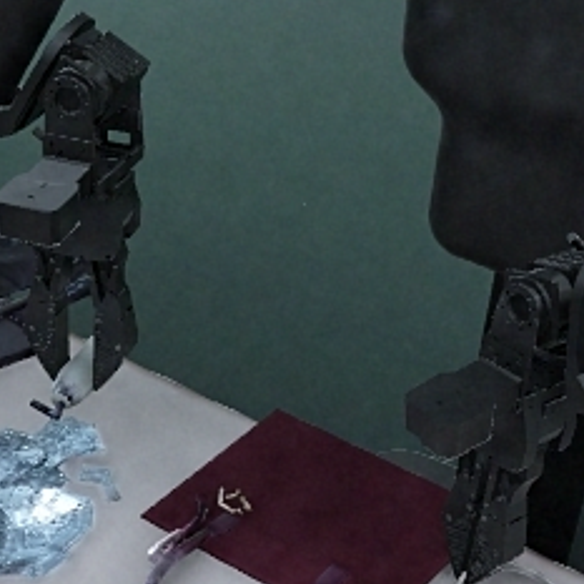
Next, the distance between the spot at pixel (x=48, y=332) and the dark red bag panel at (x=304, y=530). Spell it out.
twenty-seven centimetres

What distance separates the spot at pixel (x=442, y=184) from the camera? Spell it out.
one hundred eight centimetres

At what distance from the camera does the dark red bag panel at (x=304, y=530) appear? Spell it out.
one hundred one centimetres

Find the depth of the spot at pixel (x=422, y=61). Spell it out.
one hundred one centimetres

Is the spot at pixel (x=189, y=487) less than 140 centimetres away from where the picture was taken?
yes

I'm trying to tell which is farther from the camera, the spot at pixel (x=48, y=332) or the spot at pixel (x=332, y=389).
the spot at pixel (x=332, y=389)

